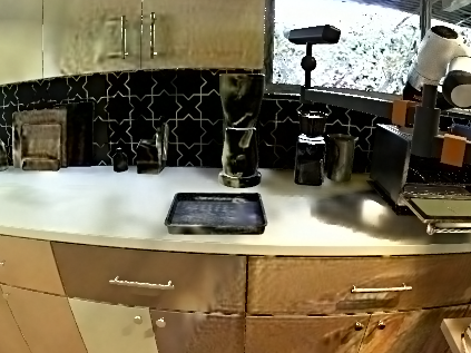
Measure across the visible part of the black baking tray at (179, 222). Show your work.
True span ≈ 28.7 cm
Edges: (167, 213), (266, 213)
Span in pixels = 266 - 167 = 99 px
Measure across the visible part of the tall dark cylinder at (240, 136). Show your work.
True span ≈ 41.3 cm
Edges: (240, 187), (242, 73)
Span in pixels = √((242 - 240)² + (187 - 73)²) = 114 px
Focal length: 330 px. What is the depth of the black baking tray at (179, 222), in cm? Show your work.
Depth = focal length · true span / span in pixels = 330 · 28.7 / 99 = 95.7 cm
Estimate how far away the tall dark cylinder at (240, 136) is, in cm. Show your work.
Depth = focal length · true span / span in pixels = 330 · 41.3 / 114 = 119.6 cm
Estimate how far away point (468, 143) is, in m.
0.278
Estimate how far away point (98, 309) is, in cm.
94.9
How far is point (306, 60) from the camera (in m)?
0.564
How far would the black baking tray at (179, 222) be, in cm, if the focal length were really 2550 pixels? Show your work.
Depth = focal length · true span / span in pixels = 2550 · 28.7 / 99 = 739.2 cm
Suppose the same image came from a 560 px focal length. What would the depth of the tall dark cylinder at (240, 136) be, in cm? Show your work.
Depth = focal length · true span / span in pixels = 560 · 41.3 / 114 = 202.9 cm
